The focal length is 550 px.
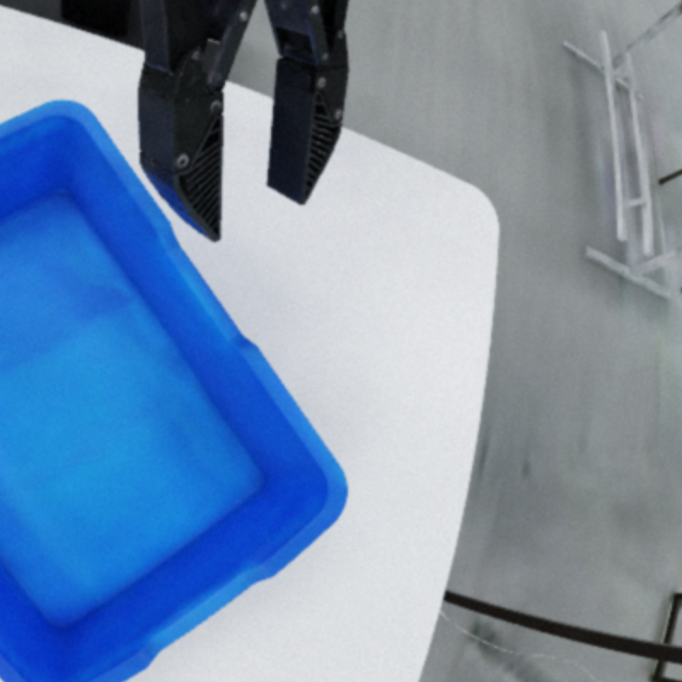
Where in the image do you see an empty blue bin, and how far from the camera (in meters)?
(12, 285), 0.329 meters

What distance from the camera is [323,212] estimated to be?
446mm

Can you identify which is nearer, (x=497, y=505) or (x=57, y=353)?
(x=57, y=353)

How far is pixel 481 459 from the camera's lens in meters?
1.387

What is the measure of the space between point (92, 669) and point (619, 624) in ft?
6.018

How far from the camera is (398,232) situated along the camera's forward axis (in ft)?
1.555

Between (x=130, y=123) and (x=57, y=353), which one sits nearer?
(x=57, y=353)

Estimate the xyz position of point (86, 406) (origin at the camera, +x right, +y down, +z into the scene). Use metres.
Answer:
(-0.168, 0.049, 0.340)

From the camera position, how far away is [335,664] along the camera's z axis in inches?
15.10

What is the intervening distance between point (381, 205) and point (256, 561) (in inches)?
12.24

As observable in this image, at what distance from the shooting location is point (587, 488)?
153.7 cm

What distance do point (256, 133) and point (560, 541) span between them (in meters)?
1.466

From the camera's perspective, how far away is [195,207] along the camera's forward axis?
0.699 feet

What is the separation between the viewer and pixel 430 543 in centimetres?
43.4

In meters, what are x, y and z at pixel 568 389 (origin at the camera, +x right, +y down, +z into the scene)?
(0.684, 0.163, 1.565)

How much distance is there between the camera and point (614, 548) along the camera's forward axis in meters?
1.556

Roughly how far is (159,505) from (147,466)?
0.029 m

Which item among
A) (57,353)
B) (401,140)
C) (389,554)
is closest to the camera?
(57,353)
